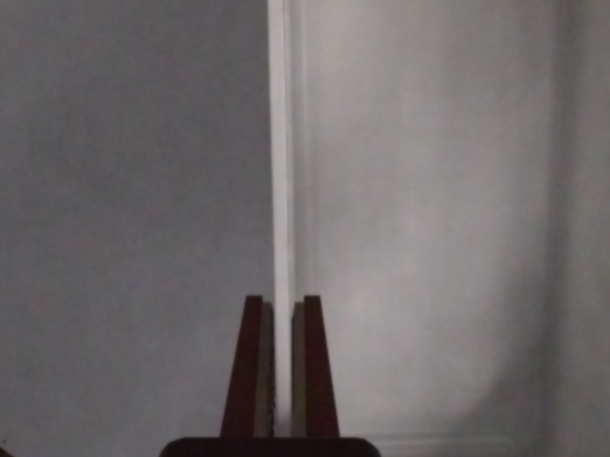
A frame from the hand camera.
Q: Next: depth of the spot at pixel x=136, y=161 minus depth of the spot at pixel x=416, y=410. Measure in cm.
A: Around 14.4 centimetres, I think.
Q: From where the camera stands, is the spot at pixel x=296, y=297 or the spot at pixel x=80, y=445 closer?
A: The nearer one is the spot at pixel x=296, y=297.
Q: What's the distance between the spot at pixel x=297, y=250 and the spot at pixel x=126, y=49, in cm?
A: 20.0 centimetres
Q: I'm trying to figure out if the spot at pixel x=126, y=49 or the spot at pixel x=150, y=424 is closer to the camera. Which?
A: Going with the spot at pixel x=126, y=49.
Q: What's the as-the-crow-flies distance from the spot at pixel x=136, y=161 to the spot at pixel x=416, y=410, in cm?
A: Somewhere around 21.5 centimetres.
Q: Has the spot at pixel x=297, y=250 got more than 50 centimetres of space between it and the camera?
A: no
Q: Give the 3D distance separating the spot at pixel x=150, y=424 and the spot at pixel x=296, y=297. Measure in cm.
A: Looks like 23.8 centimetres.
